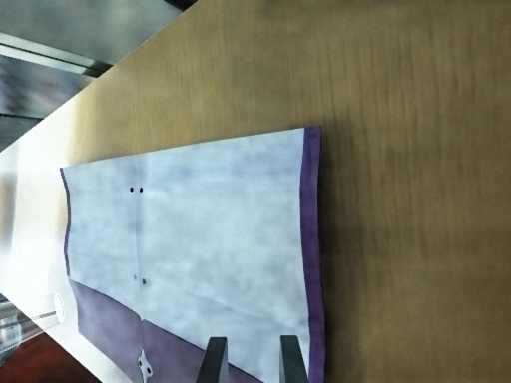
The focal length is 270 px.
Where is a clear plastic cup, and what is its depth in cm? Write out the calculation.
Pixel: (15, 327)
Opposite edges: (26, 299), (33, 337)
Size in pixels = √((33 - 26)² + (337 - 299)²) = 39 px
Physical size ≈ 6.8 cm
Depth = focal length × physical size / size in pixels = 270 × 6.8 / 39 = 47.1 cm
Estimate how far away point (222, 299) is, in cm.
24.3
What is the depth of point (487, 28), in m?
0.123
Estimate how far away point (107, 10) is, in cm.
43.5
